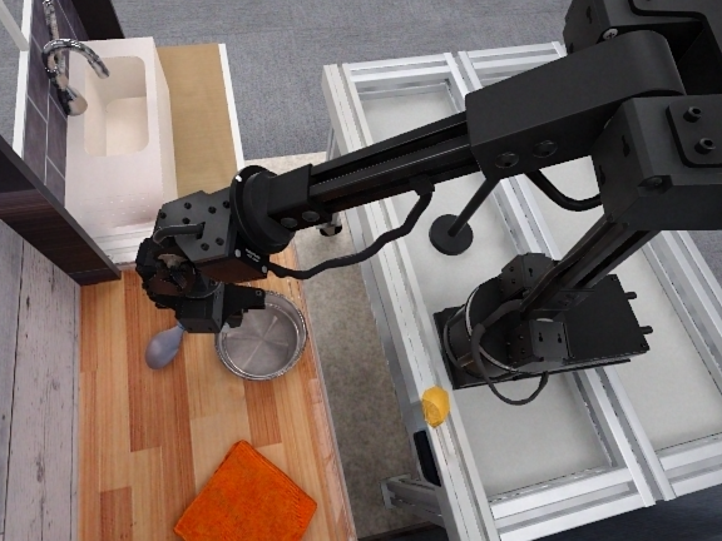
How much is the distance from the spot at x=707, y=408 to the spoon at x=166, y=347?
Around 66.2 centimetres.
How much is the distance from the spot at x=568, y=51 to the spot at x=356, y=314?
Around 91.4 centimetres.
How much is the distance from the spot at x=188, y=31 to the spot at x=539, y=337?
Around 145.8 centimetres.
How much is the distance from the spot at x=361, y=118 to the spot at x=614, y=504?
Around 55.7 centimetres.
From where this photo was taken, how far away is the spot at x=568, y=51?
19.4 centimetres from the camera.
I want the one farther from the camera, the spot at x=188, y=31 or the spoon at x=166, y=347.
The spot at x=188, y=31 is the farther one.
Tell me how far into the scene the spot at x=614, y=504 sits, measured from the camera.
48.6 centimetres.
